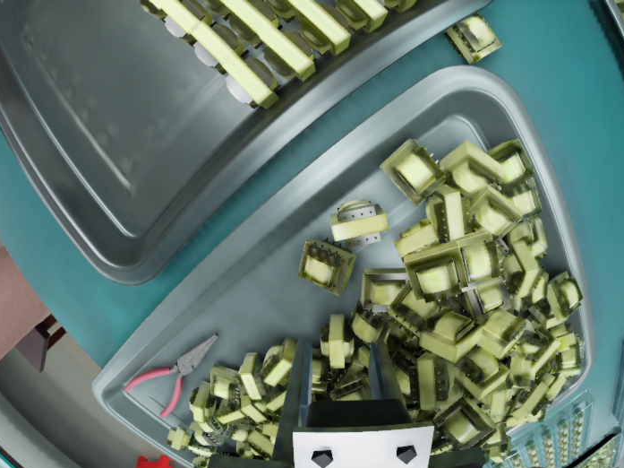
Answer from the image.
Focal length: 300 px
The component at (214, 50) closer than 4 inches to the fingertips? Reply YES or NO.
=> NO.
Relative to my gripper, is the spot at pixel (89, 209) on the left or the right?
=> Left.
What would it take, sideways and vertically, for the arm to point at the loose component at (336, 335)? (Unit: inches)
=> 0.1 inches to the left, 0.3 inches up.
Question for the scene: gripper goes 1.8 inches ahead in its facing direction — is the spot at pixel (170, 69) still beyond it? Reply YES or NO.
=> NO.
